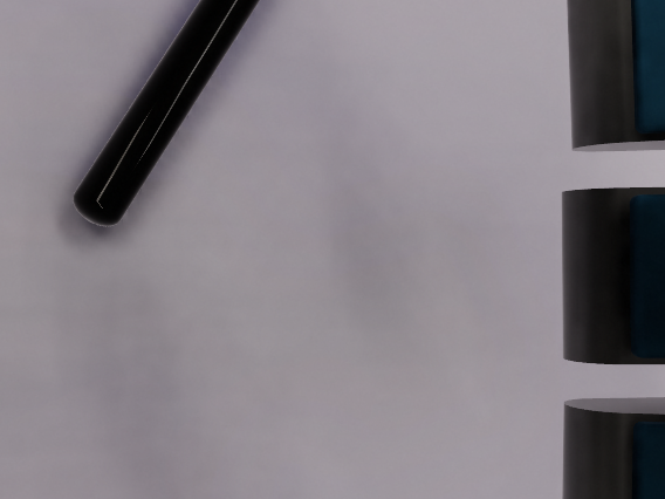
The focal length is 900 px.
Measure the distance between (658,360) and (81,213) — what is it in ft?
0.407

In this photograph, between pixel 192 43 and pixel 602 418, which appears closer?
pixel 602 418

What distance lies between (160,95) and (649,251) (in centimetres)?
11.7

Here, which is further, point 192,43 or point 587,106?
point 192,43

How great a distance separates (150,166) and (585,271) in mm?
107

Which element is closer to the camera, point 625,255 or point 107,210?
point 625,255

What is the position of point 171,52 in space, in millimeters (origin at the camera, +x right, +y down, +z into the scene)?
(-36, -44, 202)

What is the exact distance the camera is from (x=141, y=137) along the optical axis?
7.69 inches

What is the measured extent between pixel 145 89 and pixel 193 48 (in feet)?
0.047

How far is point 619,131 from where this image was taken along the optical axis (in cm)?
12.6

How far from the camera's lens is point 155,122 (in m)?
0.197

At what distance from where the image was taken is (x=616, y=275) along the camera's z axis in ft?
0.402

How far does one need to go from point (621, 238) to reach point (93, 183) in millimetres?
115

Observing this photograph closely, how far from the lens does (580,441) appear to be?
12.4 centimetres

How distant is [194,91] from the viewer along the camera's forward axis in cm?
20.3

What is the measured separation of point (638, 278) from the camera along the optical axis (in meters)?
0.120

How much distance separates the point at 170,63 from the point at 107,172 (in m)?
0.029

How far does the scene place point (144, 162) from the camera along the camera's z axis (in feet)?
0.643

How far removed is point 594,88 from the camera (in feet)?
0.420

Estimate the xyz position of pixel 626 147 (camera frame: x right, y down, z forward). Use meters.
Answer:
(0.044, -0.015, 0.134)

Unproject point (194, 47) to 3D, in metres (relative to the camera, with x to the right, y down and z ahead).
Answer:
(-0.031, -0.045, 0.202)
